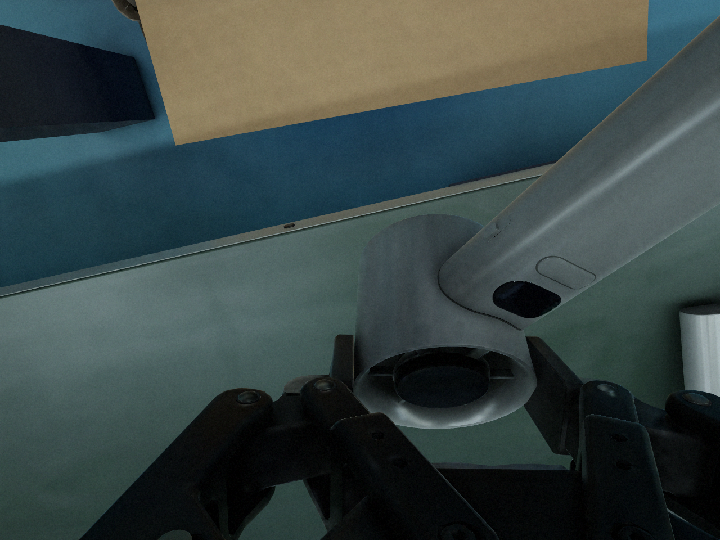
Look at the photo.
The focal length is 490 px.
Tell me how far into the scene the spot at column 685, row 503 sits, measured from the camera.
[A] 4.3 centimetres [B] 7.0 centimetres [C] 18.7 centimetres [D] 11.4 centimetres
[D]
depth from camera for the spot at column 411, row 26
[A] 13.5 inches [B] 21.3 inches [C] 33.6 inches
[B]
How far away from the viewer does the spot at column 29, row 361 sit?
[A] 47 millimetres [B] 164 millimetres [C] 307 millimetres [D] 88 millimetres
[C]
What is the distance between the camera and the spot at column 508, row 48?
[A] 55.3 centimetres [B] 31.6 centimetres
[A]
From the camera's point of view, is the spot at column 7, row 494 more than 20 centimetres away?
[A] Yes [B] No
[A]
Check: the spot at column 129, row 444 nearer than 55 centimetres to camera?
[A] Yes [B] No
[A]
